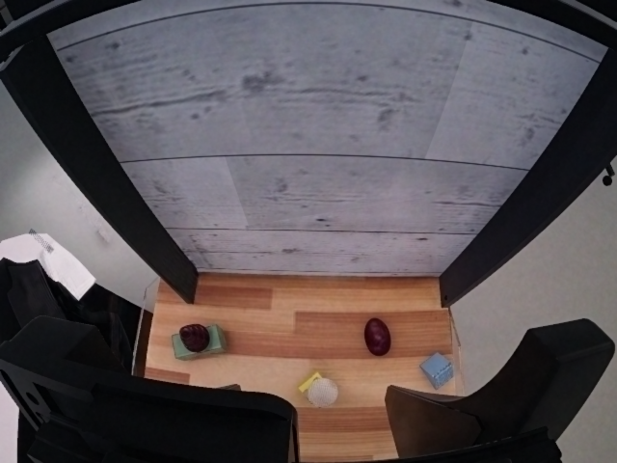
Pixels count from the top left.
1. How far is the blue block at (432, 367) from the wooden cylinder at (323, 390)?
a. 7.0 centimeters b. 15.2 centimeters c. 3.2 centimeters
b.
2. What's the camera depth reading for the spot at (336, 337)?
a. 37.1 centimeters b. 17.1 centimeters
a.
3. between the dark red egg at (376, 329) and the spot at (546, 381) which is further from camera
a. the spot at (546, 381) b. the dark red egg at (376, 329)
b.
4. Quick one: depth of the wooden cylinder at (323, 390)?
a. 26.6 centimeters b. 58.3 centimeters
a.
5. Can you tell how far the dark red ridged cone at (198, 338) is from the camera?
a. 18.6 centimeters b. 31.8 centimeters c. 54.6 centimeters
b.
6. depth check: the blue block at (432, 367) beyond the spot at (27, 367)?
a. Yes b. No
a.
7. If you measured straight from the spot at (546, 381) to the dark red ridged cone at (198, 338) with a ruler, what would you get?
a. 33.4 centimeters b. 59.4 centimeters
a.
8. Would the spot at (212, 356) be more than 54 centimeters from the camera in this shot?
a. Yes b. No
b.
